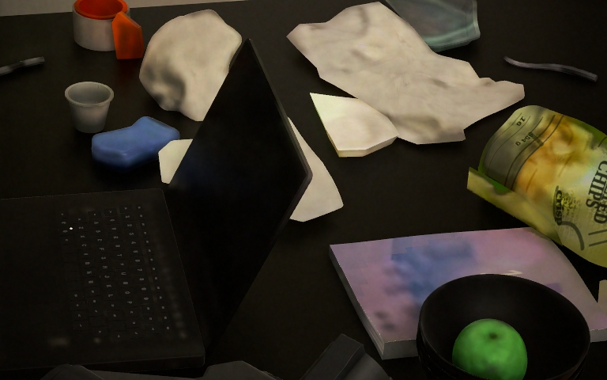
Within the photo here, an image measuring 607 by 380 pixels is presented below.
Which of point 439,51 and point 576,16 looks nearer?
point 439,51

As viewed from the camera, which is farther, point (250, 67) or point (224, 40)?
point (224, 40)

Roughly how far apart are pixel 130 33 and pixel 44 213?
0.468 meters

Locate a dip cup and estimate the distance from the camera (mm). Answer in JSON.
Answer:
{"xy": [81, 95], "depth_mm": 2079}

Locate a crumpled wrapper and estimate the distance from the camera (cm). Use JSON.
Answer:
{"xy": [174, 81], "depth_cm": 210.9}

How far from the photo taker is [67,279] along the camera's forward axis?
68.36 inches

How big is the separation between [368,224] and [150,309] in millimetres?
339

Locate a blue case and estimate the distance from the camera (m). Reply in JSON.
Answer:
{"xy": [144, 142], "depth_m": 1.984}

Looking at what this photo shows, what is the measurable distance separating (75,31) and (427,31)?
53.6 centimetres

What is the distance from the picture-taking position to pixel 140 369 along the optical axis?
1.628 metres

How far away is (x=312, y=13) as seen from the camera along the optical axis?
244.4cm

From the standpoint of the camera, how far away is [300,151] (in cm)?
160.7

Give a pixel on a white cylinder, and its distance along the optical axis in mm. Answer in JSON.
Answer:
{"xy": [109, 22], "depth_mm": 2258}

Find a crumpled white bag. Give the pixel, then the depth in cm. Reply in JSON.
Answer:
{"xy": [374, 60], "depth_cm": 225.6}

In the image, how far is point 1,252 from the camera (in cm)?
177.5

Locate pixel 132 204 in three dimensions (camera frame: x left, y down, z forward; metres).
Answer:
(0.205, 0.018, 1.884)

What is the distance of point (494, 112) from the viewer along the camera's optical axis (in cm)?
218.4

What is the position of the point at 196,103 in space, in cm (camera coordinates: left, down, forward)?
(14.4, -11.6, 210.8)

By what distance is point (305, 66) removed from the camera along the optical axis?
2.281 meters

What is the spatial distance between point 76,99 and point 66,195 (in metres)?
0.225

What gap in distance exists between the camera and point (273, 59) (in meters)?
2.292

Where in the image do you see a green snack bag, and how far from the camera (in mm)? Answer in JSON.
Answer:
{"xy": [538, 178], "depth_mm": 1907}

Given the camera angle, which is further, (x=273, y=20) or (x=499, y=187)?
(x=273, y=20)
